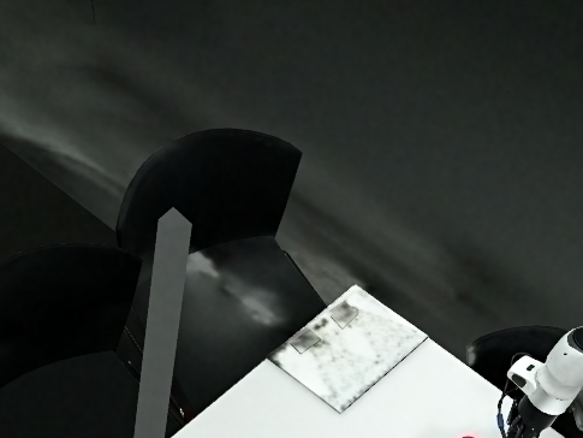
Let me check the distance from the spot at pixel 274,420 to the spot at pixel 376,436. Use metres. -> 0.21
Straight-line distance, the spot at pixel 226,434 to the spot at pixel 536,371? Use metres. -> 0.65
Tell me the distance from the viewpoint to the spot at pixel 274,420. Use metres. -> 4.12
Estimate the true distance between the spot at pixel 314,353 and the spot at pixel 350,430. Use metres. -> 0.20
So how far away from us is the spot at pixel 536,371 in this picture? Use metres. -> 3.87
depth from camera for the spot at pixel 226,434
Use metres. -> 4.08
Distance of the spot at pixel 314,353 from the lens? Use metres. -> 4.25
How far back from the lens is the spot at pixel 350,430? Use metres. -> 4.13
